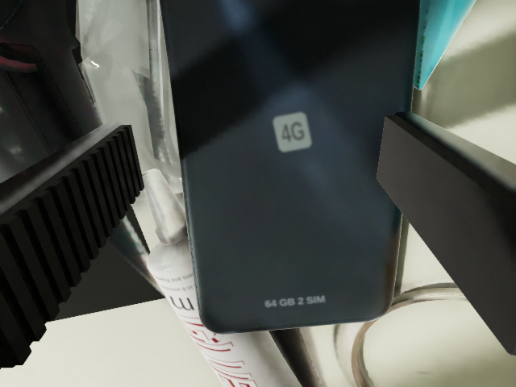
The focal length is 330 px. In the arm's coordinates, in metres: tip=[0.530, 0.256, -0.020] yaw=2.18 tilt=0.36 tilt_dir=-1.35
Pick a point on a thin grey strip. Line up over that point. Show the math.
Thin grey strip: pixel (153, 90)
Going straight down, the gripper lands at: (280, 128)
Error right in the image ~ -0.055 m
Error up in the image ~ 0.015 m
Image right, in the arm's axes = (cos(yaw), sin(yaw)) = (cos(2.18), sin(2.18)) = (-0.572, 0.820)
Image up, in the arm's axes = (-sin(yaw), cos(yaw)) = (-0.820, -0.572)
Move = error right * image right + error up * image up = -0.055 * (-0.572, 0.820) + 0.015 * (-0.820, -0.572) = (0.019, -0.054) m
Goal = tip + move = (0.530, 0.256) + (0.019, -0.054) = (0.549, 0.202) m
Length of the move = sqrt(0.019**2 + (-0.054)**2) = 0.057 m
Lined up already (within 0.02 m)? 0.057 >= 0.02, so no
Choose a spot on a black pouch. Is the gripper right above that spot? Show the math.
Black pouch: pixel (14, 68)
Going straight down, the gripper lands at: (280, 128)
Error right in the image ~ -0.100 m
Error up in the image ~ 0.026 m
Image right, in the arm's axes = (cos(yaw), sin(yaw)) = (cos(2.18), sin(2.18)) = (-0.572, 0.820)
Image up, in the arm's axes = (-sin(yaw), cos(yaw)) = (-0.820, -0.572)
Move = error right * image right + error up * image up = -0.100 * (-0.572, 0.820) + 0.026 * (-0.820, -0.572) = (0.036, -0.097) m
Goal = tip + move = (0.530, 0.256) + (0.036, -0.097) = (0.566, 0.159) m
Length of the move = sqrt(0.036**2 + (-0.097)**2) = 0.103 m
Lined up (within 0.02 m)? 0.103 >= 0.02, so no
